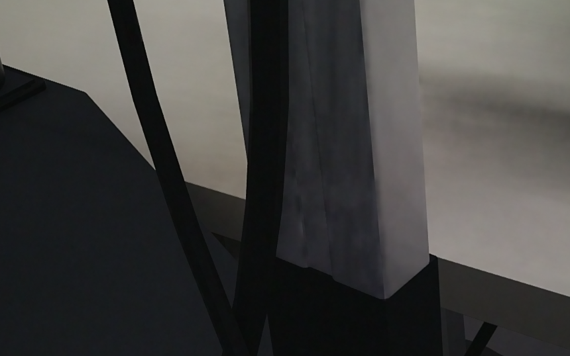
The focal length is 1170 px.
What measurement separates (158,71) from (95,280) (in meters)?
0.25

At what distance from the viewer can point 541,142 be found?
51.4 centimetres

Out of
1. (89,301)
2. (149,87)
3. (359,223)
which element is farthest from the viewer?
(89,301)

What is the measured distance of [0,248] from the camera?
0.43 m

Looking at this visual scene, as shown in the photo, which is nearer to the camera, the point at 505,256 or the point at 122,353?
the point at 122,353

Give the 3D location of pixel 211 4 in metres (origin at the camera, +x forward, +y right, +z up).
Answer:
(0.705, -0.044, 0.104)

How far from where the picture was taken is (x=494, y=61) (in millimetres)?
587

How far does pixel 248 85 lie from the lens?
0.27 meters

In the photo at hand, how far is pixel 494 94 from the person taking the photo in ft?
1.83

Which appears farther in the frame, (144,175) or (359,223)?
(144,175)

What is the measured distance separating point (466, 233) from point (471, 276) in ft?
0.08

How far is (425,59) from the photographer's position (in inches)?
23.63

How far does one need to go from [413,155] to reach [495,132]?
27.0 cm

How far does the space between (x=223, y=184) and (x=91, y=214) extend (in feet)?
0.31

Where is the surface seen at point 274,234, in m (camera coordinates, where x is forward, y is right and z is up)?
(0.252, -0.002, -0.012)

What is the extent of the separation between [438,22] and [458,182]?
0.17 meters

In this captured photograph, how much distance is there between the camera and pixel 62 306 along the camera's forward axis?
1.284 feet

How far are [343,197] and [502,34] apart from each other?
0.37 metres

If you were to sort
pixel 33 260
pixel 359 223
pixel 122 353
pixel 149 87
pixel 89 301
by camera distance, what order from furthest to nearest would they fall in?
1. pixel 33 260
2. pixel 89 301
3. pixel 122 353
4. pixel 359 223
5. pixel 149 87

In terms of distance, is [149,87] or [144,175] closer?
[149,87]

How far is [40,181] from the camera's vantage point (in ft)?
1.53

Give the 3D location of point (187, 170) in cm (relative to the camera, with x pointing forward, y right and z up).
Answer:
(53.7, -4.5, 0.3)

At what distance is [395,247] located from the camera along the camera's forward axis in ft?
0.89
